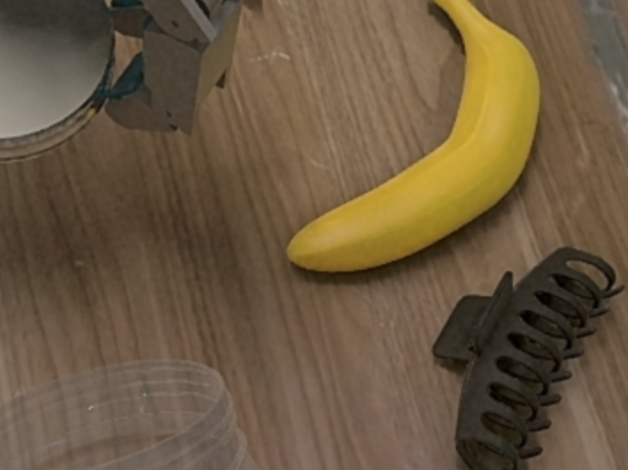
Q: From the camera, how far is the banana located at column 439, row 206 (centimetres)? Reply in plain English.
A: Somewhere near 60.5 centimetres.
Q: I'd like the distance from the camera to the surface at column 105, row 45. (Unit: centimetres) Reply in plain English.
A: Roughly 48.6 centimetres from the viewpoint.
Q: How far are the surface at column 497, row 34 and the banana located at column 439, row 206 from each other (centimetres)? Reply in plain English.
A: Roughly 10.2 centimetres.
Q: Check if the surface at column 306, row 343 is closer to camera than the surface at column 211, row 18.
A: no
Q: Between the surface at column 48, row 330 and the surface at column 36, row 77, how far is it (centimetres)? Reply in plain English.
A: 13.8 centimetres
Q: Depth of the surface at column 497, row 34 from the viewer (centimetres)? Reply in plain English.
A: The surface at column 497, row 34 sits about 65.6 centimetres away.
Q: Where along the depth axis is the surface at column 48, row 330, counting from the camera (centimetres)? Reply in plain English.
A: I'd estimate 57.4 centimetres.
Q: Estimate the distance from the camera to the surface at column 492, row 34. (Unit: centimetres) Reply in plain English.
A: The depth is 65.6 centimetres.
